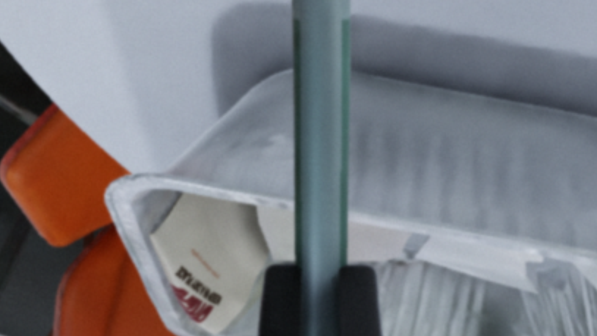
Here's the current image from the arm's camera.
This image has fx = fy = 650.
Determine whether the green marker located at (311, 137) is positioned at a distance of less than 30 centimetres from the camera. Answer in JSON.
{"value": true}
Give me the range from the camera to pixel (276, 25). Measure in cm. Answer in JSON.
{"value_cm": 33}
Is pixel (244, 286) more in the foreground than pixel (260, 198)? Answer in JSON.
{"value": false}
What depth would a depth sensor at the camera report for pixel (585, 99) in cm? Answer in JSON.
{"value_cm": 33}
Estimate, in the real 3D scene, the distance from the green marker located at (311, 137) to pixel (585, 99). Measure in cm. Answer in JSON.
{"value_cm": 26}
